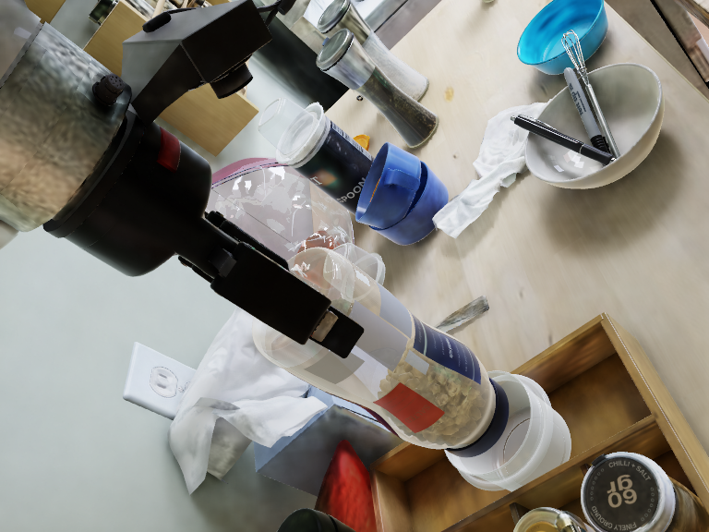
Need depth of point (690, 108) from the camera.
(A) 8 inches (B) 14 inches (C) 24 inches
C

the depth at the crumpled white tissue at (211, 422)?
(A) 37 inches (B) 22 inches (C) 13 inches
B

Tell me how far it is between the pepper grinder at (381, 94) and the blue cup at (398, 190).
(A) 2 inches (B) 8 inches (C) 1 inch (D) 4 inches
B

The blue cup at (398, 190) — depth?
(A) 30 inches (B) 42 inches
A

